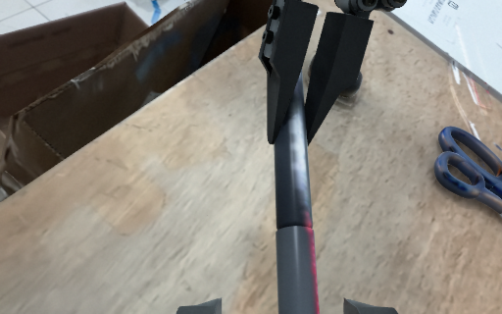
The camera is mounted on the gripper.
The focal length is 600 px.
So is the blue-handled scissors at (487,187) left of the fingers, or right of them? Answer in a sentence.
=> The lateral correction needed for the blue-handled scissors at (487,187) is to the right.
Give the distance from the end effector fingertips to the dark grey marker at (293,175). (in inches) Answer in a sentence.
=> The dark grey marker at (293,175) is located 2 in from the end effector's fingertips.
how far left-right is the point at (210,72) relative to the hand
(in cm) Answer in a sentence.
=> The side offset from the fingertips to the point at (210,72) works out to 5 cm to the left.
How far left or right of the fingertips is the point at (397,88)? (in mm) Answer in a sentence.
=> The side-to-side move that centers the gripper on the point at (397,88) is 133 mm to the right.
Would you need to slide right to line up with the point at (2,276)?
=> no
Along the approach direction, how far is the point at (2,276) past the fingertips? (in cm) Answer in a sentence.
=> The axial distance from the jaws to the point at (2,276) is 11 cm.
